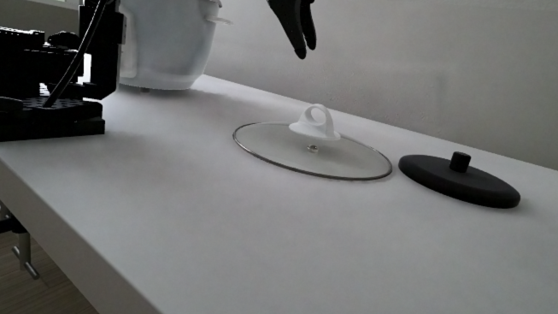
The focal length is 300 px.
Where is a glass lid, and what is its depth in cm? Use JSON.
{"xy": [307, 141], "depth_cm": 33.0}
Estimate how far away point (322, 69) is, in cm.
77.2
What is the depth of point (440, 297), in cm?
15.4
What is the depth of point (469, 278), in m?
0.174
